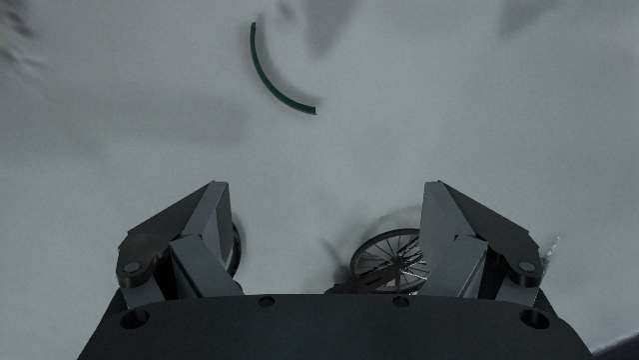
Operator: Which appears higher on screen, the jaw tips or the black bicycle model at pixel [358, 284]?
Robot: the jaw tips
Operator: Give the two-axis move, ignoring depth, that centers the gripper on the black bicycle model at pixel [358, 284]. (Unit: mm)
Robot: right 25 millimeters, down 107 millimeters
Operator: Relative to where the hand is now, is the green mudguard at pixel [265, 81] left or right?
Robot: left
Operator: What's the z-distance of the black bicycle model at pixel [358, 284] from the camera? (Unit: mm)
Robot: around 285 millimeters
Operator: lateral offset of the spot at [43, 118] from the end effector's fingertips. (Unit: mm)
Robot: left 138 millimeters
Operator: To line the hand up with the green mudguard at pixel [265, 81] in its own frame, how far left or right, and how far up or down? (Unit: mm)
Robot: left 28 millimeters, up 38 millimeters
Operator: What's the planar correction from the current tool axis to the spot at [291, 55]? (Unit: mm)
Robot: left 16 millimeters, up 48 millimeters
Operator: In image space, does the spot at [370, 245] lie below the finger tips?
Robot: yes
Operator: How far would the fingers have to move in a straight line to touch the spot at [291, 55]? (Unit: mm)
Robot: around 78 millimeters
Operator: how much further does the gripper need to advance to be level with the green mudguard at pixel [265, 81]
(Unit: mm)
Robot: around 52 millimeters
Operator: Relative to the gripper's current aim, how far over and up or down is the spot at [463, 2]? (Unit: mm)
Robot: right 65 millimeters, up 72 millimeters
